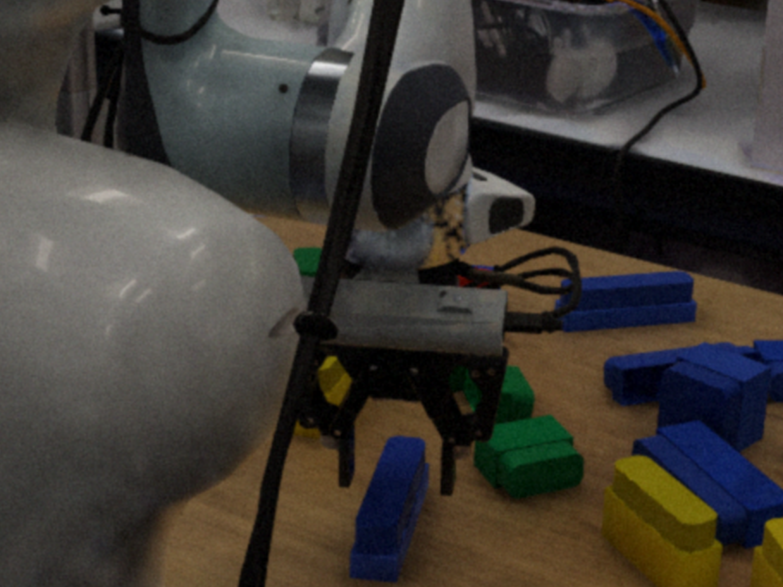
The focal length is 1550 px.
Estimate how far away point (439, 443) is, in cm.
118.2
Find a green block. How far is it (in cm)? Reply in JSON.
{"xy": [532, 458], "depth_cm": 110.6}
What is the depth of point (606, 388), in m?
1.283
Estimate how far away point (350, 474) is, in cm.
102.6
